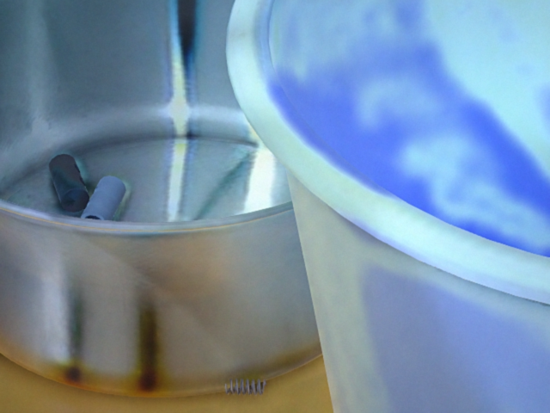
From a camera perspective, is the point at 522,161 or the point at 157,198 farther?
the point at 157,198

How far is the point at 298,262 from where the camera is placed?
1.391 ft

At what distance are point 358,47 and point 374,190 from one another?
0.339 feet

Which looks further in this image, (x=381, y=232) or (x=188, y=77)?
(x=188, y=77)

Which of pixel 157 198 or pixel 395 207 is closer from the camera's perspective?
pixel 395 207

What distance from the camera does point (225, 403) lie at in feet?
1.390

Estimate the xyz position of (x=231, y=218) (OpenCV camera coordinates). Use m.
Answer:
(-0.010, 0.003, 0.389)

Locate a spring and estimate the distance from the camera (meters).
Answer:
[237, 390], 0.423 meters

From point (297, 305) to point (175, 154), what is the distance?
97 mm

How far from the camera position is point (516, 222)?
0.438 meters

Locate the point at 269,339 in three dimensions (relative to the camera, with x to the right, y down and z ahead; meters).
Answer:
(-0.001, 0.032, 0.426)

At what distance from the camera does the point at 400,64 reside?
40.3 centimetres

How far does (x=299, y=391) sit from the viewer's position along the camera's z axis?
0.427 metres

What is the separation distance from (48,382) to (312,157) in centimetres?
15.3

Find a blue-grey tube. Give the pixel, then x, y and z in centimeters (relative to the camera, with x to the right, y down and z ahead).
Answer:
[100, 204], at (-4.7, -0.1, 47.4)

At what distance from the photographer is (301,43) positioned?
0.367m

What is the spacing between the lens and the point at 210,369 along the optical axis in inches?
16.65

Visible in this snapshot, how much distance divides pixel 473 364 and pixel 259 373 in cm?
12.9

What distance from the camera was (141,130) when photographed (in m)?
0.515
